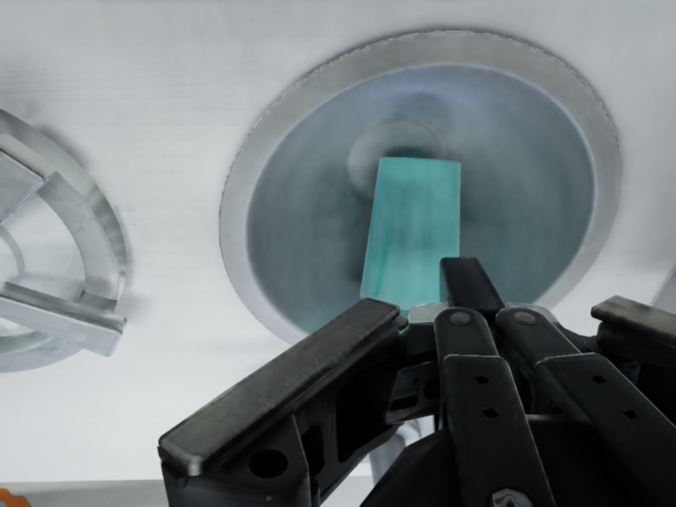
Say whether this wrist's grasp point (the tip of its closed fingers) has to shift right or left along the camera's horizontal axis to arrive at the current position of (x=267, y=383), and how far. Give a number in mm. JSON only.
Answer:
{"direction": "left", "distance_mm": 50}

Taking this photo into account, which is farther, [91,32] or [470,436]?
[91,32]

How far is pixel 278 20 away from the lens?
0.170 metres

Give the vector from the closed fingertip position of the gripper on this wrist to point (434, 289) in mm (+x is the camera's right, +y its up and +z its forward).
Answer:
(6, -6, 72)

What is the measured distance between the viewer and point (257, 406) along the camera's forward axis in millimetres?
89

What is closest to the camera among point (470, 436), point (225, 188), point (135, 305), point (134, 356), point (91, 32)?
point (470, 436)

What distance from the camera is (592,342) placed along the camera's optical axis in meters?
0.120

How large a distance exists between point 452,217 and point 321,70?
3.85 inches

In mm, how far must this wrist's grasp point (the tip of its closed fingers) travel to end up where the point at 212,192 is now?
99

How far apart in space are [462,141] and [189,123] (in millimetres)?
137

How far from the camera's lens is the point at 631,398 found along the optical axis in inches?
3.48

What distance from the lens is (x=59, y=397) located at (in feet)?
0.895

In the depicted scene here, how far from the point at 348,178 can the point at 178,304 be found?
105 mm

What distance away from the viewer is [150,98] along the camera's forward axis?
182mm

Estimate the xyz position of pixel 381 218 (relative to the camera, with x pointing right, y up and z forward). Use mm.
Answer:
(20, 16, 247)

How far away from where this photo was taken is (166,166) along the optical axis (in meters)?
0.198

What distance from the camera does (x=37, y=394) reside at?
10.63 inches

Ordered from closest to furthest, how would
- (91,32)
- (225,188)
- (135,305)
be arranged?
(91,32), (225,188), (135,305)

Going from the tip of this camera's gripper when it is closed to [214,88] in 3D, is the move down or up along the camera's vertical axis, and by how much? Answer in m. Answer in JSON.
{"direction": "up", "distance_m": 0.066}

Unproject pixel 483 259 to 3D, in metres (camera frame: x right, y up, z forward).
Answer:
(0.075, -0.003, 0.280)

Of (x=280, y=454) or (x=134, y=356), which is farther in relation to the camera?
(x=134, y=356)

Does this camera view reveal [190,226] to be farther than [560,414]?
Yes

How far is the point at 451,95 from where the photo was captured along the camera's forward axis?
24.3cm

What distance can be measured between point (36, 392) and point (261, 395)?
22.8 cm

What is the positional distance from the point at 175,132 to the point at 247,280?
70 mm

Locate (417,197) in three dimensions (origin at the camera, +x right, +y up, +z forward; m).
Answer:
(0.035, 0.024, 0.237)

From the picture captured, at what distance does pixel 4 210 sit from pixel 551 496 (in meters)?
0.176
